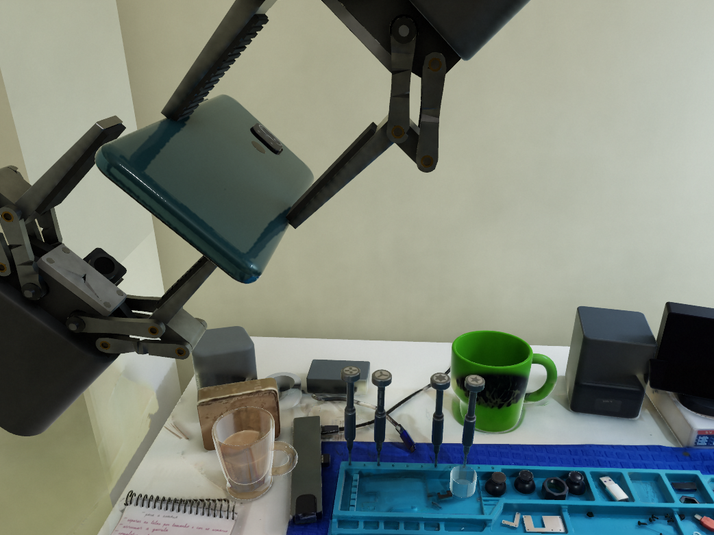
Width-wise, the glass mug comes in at 6.1cm.
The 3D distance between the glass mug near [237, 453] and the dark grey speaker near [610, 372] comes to 43.5cm.
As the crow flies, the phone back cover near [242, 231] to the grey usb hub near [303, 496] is 39.6cm.
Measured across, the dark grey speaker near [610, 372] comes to 10.6cm.
